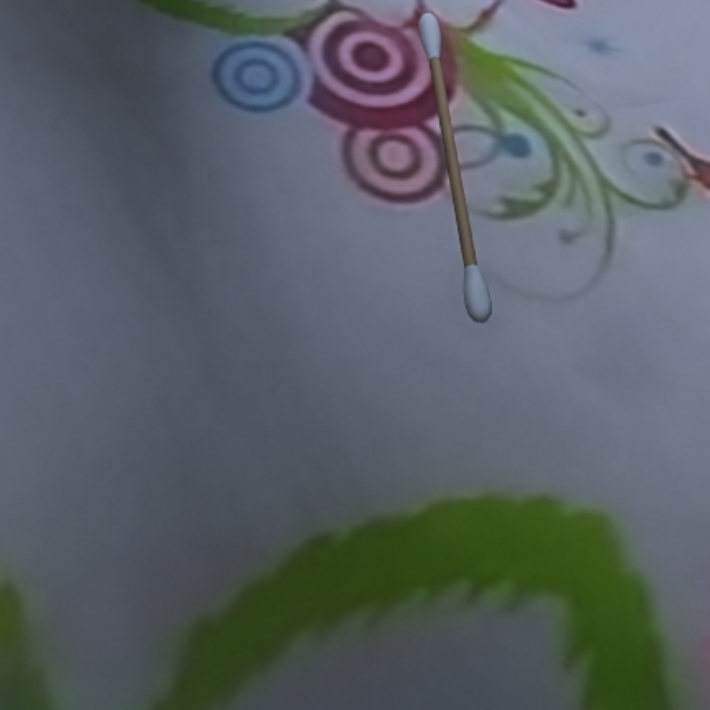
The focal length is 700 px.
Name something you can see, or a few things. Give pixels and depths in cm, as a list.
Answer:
- cotton swab (479,291): 10.7 cm

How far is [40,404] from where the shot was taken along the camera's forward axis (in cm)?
9.2

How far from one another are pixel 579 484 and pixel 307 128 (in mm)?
71

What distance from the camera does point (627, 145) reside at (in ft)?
0.416

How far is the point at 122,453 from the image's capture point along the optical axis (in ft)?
0.298

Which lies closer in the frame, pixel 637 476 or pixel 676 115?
pixel 637 476

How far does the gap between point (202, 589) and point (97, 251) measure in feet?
0.169

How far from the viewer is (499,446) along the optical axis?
0.099 m

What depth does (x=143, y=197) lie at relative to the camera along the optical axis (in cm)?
10.8

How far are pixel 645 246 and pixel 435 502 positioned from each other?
0.188 ft

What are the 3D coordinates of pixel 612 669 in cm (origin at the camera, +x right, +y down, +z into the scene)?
(3.1, 3.8, 8.8)

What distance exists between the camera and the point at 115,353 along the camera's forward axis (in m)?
0.097

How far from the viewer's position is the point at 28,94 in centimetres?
11.4

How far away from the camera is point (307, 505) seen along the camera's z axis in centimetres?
9.1

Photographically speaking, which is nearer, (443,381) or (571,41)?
(443,381)

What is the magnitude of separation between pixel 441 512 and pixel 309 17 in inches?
3.69

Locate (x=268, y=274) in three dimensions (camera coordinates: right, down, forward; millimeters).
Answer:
(-13, -12, 105)

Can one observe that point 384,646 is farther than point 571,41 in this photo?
No
